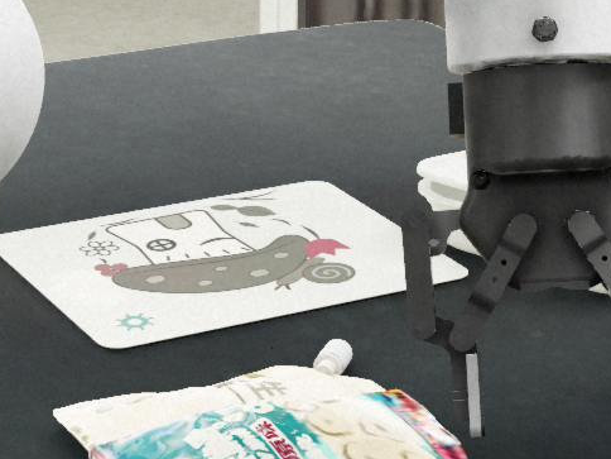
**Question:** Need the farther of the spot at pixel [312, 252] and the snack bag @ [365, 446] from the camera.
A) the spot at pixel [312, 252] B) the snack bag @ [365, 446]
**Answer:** A

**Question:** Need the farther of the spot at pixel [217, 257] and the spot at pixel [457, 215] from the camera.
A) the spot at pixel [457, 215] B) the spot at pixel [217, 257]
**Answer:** B

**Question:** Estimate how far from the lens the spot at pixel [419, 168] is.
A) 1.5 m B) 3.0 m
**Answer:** A

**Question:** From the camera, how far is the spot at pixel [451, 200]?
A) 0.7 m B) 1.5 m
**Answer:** B

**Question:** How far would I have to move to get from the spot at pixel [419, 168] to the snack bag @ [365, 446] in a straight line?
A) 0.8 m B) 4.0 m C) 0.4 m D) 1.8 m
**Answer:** C

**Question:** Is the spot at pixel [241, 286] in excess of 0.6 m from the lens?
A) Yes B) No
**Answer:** A

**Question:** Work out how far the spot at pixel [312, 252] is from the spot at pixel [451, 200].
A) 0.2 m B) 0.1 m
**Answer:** B

